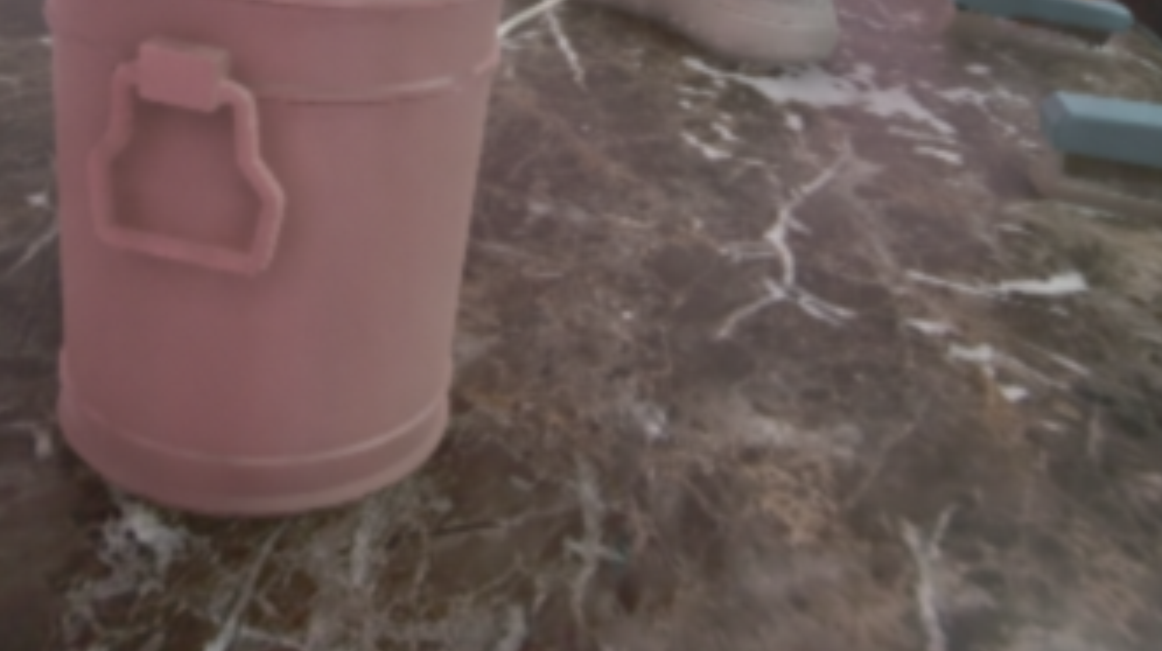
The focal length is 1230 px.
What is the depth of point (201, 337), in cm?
24.2
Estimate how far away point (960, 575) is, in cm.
28.2
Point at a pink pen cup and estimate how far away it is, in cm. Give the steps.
Position in the image: (299, 215)
Opposite edges: (59, 201), (465, 245)
Size in the image = √((465 - 59)² + (245 - 201)²) = 408 px
Physical size ≈ 8.2 cm
Depth = focal length × physical size / size in the image = 1230 × 8.2 / 408 = 24.7 cm
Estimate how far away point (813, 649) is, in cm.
25.2
